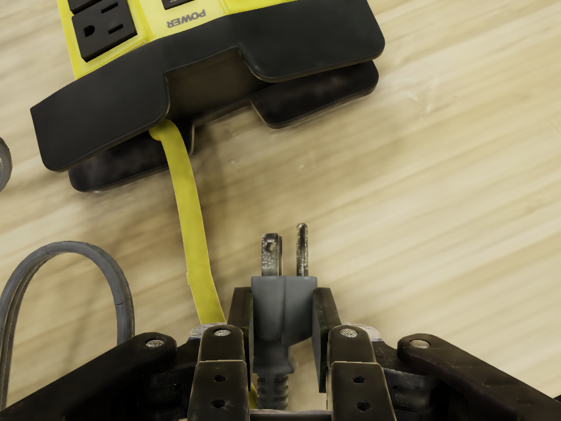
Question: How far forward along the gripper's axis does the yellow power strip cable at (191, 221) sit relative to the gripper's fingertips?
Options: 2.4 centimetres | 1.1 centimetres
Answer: 2.4 centimetres

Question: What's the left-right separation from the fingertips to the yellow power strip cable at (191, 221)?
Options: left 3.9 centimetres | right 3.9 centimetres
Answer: left 3.9 centimetres

